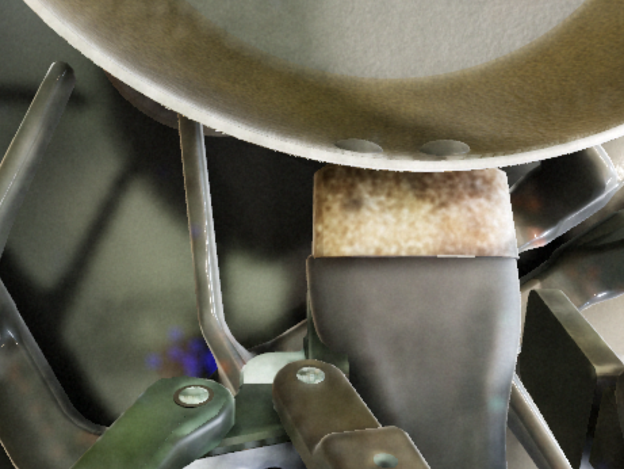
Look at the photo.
The actual distance between the surface at 458,258 and the surface at 561,103 is close to 48 millimeters.
The straight-line distance between the surface at 237,452 and the surface at 446,114 is 91 millimeters.
Looking through the camera, the surface at 561,103 is about 168 millimeters away.
